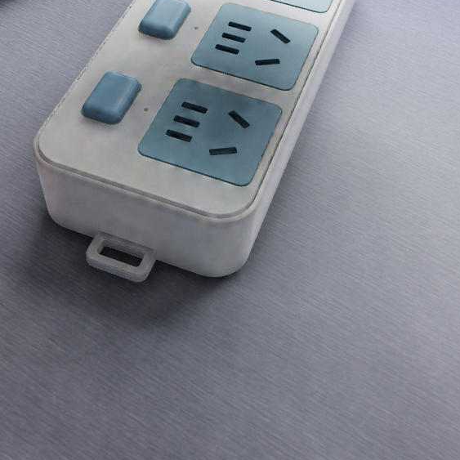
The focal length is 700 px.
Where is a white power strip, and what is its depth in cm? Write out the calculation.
Pixel: (245, 33)
Endpoints: (98, 47), (300, 131)
Span in pixels = sqrt((300 - 98)^2 + (131 - 47)^2) = 219 px
Physical span: about 7.1 cm
Depth = focal length * physical span / span in pixels = 700 * 7.1 / 219 = 22.7 cm
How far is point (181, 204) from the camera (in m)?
0.192
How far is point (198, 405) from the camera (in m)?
0.191
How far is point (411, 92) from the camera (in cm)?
26.6
